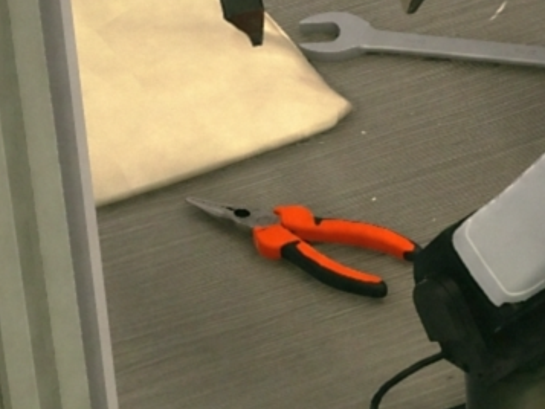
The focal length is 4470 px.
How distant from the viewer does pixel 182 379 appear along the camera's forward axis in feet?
8.922

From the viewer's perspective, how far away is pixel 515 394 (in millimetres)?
2577

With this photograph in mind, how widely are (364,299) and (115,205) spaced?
196 mm

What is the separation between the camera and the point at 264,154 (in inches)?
114.23

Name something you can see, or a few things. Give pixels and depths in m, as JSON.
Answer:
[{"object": "large grey wrench", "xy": [345, 46], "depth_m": 2.977}, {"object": "orange pliers", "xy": [296, 222], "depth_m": 2.816}]

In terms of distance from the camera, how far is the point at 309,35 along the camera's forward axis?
118.43 inches

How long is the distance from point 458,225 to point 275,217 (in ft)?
0.980

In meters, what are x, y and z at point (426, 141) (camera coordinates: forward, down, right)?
(2.899, -0.041, 0.100)

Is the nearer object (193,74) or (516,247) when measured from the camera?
(516,247)

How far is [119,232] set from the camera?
2845 millimetres

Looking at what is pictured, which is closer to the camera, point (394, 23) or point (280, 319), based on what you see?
point (280, 319)

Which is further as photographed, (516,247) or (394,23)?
(394,23)

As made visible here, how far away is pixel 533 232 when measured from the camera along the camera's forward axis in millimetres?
2483

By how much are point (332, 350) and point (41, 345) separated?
61.1 centimetres

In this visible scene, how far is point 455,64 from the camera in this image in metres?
2.967

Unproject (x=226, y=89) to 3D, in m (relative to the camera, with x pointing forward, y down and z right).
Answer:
(2.943, -0.076, -0.030)

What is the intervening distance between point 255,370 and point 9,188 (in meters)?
0.659

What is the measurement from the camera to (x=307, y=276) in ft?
9.161
